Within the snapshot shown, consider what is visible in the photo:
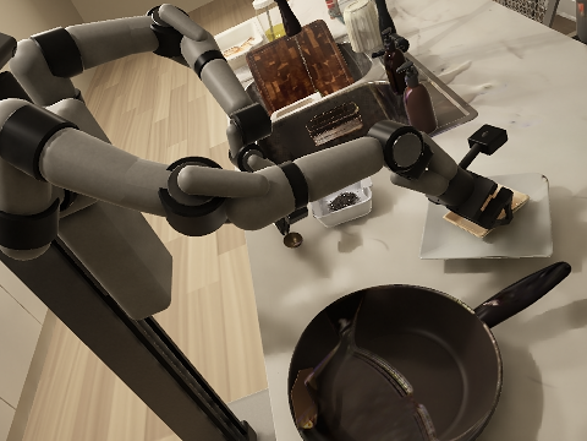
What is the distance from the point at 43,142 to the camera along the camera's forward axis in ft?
2.022

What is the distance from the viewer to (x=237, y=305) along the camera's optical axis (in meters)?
2.307

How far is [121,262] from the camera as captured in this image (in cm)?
90.5

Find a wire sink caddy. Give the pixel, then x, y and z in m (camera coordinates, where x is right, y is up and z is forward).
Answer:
(336,112), at (0.129, 0.324, 1.514)

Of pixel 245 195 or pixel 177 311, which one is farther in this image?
pixel 177 311

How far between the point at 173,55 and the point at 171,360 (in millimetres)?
692

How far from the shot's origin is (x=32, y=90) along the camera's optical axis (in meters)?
0.887

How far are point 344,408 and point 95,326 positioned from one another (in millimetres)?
569

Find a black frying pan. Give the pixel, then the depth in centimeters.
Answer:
(358, 388), 74.5 centimeters

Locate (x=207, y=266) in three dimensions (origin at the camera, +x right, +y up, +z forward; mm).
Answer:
(-450, -239, 2609)

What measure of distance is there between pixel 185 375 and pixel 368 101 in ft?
3.041

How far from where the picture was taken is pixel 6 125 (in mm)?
621

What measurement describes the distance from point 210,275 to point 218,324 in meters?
0.349

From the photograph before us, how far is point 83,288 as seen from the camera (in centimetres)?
96.7

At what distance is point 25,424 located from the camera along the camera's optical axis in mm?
2214

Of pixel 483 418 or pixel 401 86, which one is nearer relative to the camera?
pixel 483 418

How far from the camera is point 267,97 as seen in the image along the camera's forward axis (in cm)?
173.8

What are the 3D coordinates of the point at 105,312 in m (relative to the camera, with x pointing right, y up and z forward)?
(-0.382, -0.188, 1.012)

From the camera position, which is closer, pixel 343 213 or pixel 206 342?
pixel 343 213
